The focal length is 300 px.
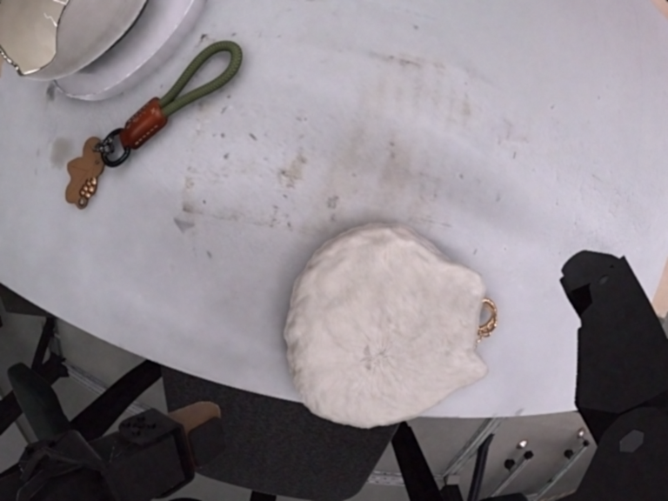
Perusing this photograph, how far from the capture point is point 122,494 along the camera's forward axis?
0.065 metres

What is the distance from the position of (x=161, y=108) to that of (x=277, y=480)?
733mm

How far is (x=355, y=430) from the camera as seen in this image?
0.481 metres

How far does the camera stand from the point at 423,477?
39.2 cm

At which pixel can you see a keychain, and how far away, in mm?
(77, 190), 172 mm

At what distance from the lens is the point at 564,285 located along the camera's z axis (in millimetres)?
77

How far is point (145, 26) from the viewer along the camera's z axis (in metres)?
0.134

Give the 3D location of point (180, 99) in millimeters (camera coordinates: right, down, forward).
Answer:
(-96, -94, 152)

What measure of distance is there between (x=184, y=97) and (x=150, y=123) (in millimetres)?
29

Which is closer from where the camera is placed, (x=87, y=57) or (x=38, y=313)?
(x=87, y=57)

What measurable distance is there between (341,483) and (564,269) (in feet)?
2.282

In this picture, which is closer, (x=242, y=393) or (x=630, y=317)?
(x=630, y=317)

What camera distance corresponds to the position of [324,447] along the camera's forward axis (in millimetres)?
497

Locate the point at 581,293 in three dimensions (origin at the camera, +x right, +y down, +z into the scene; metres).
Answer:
(0.073, 0.013, 0.066)

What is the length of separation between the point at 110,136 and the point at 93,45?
2.82 inches

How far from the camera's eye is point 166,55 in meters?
0.149

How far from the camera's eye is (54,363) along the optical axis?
93.8 cm

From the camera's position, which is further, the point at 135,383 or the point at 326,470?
the point at 326,470

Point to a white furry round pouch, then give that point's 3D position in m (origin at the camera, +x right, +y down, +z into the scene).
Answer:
[388,295], at (0.030, 0.025, 0.160)
